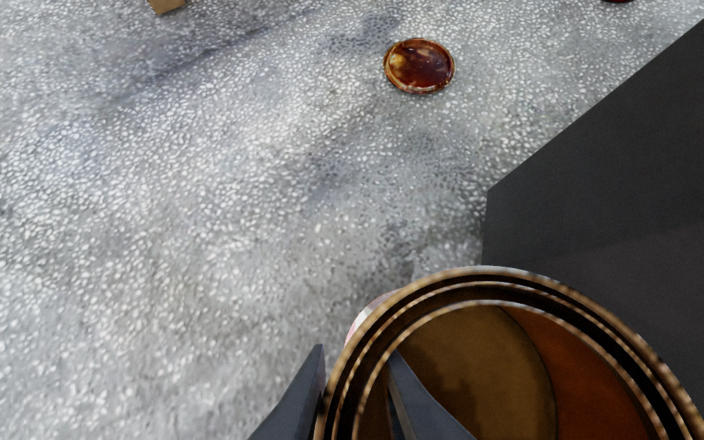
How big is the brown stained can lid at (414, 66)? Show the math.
Physical size ≈ 10.8 cm
Opposite edges: (383, 66), (455, 66)
Size in the image = 455 − 383 = 72 px
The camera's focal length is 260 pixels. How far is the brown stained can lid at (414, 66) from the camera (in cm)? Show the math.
Distance from the camera = focal length × physical size / size in the image = 260 × 10.8 / 72 = 39.0 cm
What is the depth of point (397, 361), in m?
0.081
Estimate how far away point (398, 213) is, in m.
0.318
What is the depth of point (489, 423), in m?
0.122
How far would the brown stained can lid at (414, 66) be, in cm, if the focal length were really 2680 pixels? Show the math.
Distance from the camera = focal length × physical size / size in the image = 2680 × 10.8 / 72 = 402.0 cm
